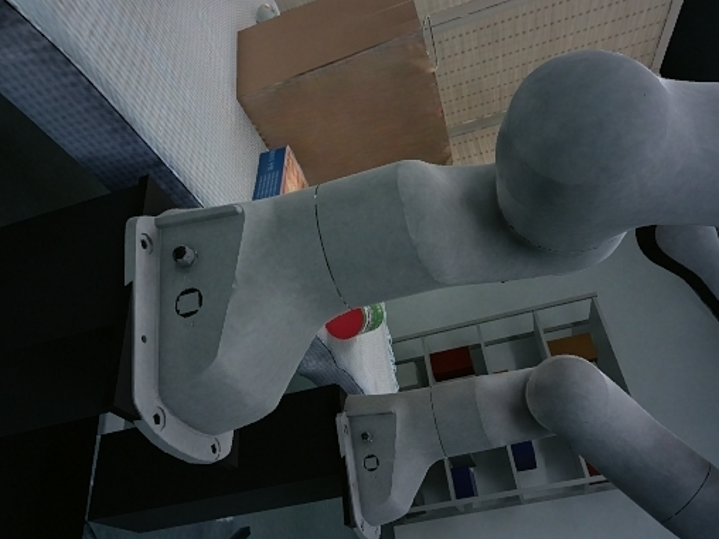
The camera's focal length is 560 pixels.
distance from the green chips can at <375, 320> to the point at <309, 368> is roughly 156 mm
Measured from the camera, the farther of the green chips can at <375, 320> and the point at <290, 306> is the green chips can at <375, 320>.
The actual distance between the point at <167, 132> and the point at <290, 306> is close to 233 mm.
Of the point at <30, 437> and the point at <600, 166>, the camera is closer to the point at <600, 166>.
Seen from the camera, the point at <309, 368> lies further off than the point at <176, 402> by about 532 mm.
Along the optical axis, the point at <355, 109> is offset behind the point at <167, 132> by 267 mm.
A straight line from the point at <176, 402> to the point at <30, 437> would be 773 mm long.
